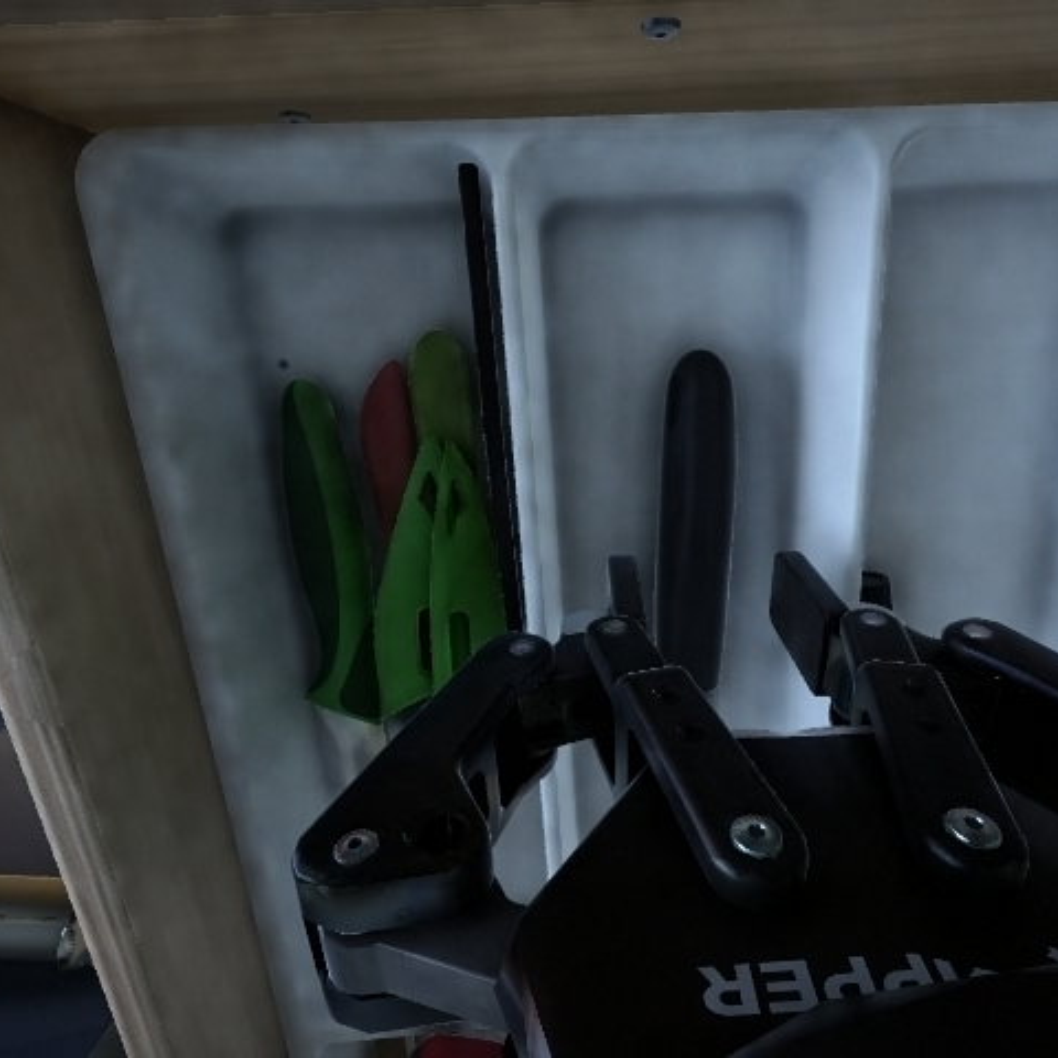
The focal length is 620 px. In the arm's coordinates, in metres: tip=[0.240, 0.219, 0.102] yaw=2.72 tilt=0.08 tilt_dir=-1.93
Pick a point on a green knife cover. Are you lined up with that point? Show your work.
Green knife cover: at (408, 596)
Spot straight below the gripper: (688, 560)
Offset right in the image ≈ -0.092 m
Offset up in the image ≈ -0.015 m
Image right, in the arm's axes = (cos(yaw), sin(yaw)) = (cos(2.72), sin(2.72)) = (-0.912, 0.409)
Image up, in the arm's axes = (-sin(yaw), cos(yaw)) = (-0.409, -0.912)
Move = offset right × image right + offset up × image up = -0.092 × (-0.912, 0.409) + (-0.015) × (-0.409, -0.912) = (0.090, -0.024) m
New position = tip + move = (0.240, 0.219) + (0.090, -0.024) = (0.330, 0.195) m
Length of the move = √(0.090² + (-0.024)²) = 0.093 m
Lined up (within 0.02 m)? 0.093 ≥ 0.02, so no
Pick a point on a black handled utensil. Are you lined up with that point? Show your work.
Black handled utensil: at (699, 486)
Spot straight below the gripper: (688, 560)
Offset right in the image ≈ 0.003 m
Offset up in the image ≈ 0.024 m
Image right, in the arm's axes = (cos(yaw), sin(yaw)) = (cos(2.72), sin(2.72)) = (-0.912, 0.409)
Image up, in the arm's axes = (-sin(yaw), cos(yaw)) = (-0.409, -0.912)
Move = offset right × image right + offset up × image up = 0.003 × (-0.912, 0.409) + 0.024 × (-0.409, -0.912) = (-0.013, -0.021) m
New position = tip + move = (0.240, 0.219) + (-0.013, -0.021) = (0.227, 0.198) m
Length of the move = √((-0.013)² + (-0.021)²) = 0.025 m
Lined up (within 0.02 m)? 0.025 ≥ 0.02, so no
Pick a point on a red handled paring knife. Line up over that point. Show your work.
Red handled paring knife: at (393, 468)
Spot straight below the gripper: (688, 560)
Offset right in the image ≈ -0.093 m
Offset up in the image ≈ 0.029 m
Image right, in the arm's axes = (cos(yaw), sin(yaw)) = (cos(2.72), sin(2.72)) = (-0.912, 0.409)
Image up, in the arm's axes = (-sin(yaw), cos(yaw)) = (-0.409, -0.912)
Move = offset right × image right + offset up × image up = -0.093 × (-0.912, 0.409) + 0.029 × (-0.409, -0.912) = (0.073, -0.064) m
New position = tip + move = (0.240, 0.219) + (0.073, -0.064) = (0.313, 0.155) m
Length of the move = √(0.073² + (-0.064)²) = 0.097 m
Lined up already (within 0.02 m)? 0.097 ≥ 0.02, so no
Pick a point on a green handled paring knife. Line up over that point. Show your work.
Green handled paring knife: at (452, 415)
Spot straight below the gripper: (688, 560)
Offset right in the image ≈ -0.072 m
Offset up in the image ≈ 0.044 m
Image right, in the arm's axes = (cos(yaw), sin(yaw)) = (cos(2.72), sin(2.72)) = (-0.912, 0.409)
Image up, in the arm's axes = (-sin(yaw), cos(yaw)) = (-0.409, -0.912)
Move = offset right × image right + offset up × image up = -0.072 × (-0.912, 0.409) + 0.044 × (-0.409, -0.912) = (0.048, -0.070) m
New position = tip + move = (0.240, 0.219) + (0.048, -0.070) = (0.288, 0.149) m
Length of the move = √(0.048² + (-0.070)²) = 0.085 m
Lined up already (within 0.02 m)? 0.085 ≥ 0.02, so no
